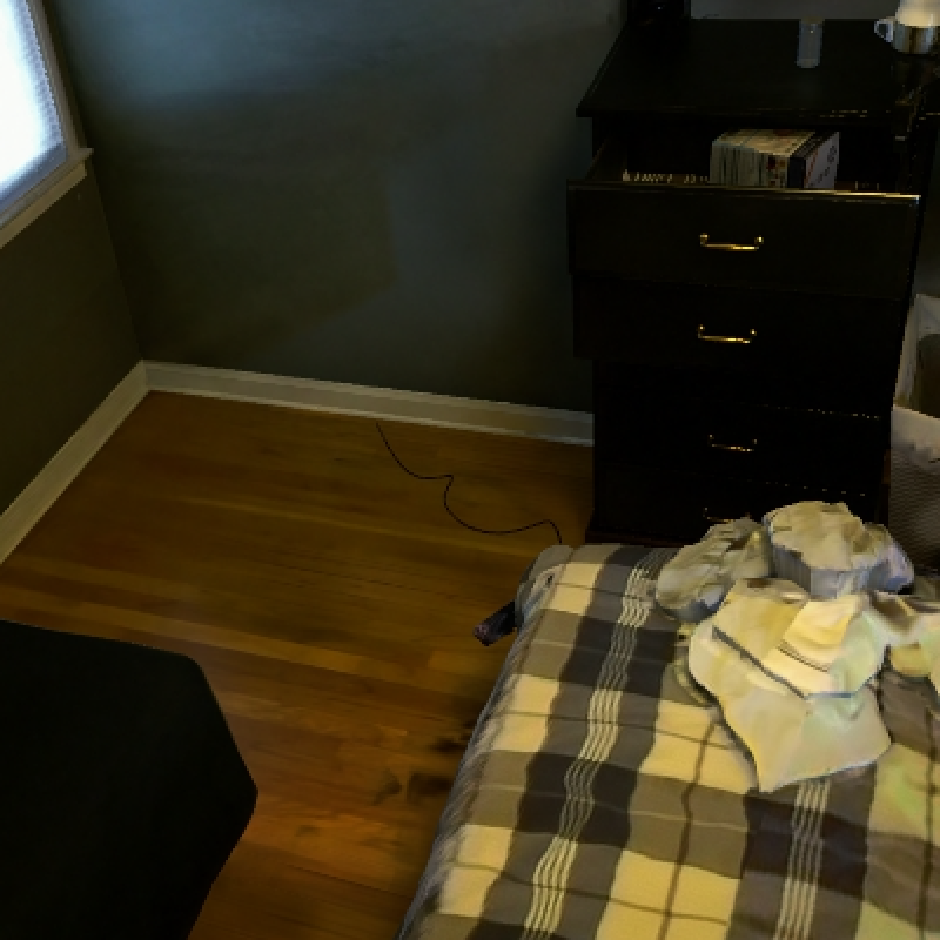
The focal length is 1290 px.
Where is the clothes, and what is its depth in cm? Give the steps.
Location: (800, 649)
Opposite edges: (865, 524), (877, 758)
Size in the image = √((877 - 865)² + (758 - 524)²) = 234 px
True size ≈ 37.5 cm
Distance = focal length × true size / size in the image = 1290 × 37.5 / 234 = 206.7 cm
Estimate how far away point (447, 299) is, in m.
3.507
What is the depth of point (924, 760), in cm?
187.3
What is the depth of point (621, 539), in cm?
312.4
